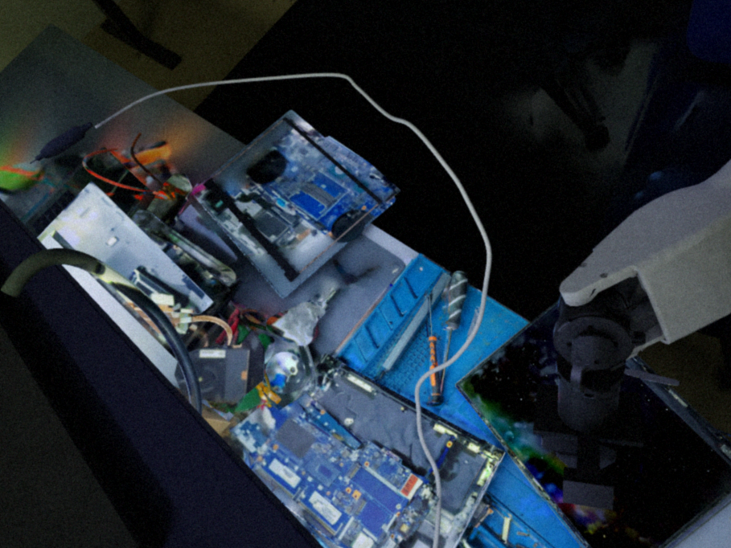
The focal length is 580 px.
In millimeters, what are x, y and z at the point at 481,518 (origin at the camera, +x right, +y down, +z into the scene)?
(150, 317, 754)

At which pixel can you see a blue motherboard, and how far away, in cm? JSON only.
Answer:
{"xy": [366, 488], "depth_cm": 78.2}

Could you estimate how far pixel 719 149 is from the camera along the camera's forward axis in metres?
1.24

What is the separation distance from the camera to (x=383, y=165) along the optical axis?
2.04 metres

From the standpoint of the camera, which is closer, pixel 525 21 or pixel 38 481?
pixel 38 481

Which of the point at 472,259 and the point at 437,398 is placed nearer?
the point at 437,398

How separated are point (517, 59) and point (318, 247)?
139.9 cm

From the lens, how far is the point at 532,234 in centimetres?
173.8

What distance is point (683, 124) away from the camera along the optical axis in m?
1.29

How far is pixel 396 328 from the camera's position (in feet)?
2.99

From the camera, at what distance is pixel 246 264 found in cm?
106.5

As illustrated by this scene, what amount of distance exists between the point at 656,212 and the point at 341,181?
62.5cm

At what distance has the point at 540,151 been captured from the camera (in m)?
1.85

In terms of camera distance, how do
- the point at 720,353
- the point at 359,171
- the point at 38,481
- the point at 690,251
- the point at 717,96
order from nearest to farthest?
the point at 38,481, the point at 690,251, the point at 359,171, the point at 717,96, the point at 720,353

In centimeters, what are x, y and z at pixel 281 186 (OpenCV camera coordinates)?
(-15.8, -16.3, 109.0)

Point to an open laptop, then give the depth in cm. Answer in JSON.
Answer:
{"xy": [256, 182], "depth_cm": 111.5}

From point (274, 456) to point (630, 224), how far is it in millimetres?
587

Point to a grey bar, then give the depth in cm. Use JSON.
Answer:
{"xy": [416, 319], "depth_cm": 89.2}

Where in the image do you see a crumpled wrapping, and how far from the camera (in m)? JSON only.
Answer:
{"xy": [298, 321], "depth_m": 0.938}

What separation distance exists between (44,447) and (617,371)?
0.48 m

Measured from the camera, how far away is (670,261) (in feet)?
1.56
